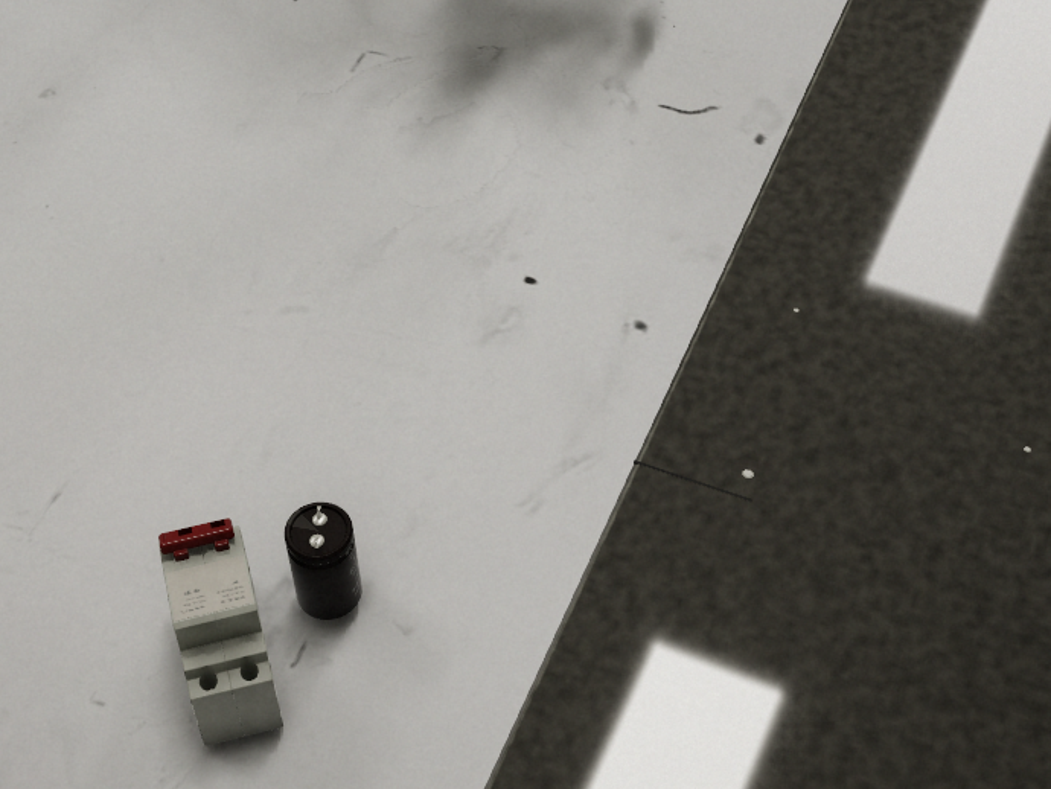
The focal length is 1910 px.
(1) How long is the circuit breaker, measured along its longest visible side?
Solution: 0.089 metres
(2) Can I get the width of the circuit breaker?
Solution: 0.034 metres
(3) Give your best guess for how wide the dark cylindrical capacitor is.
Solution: 0.029 metres
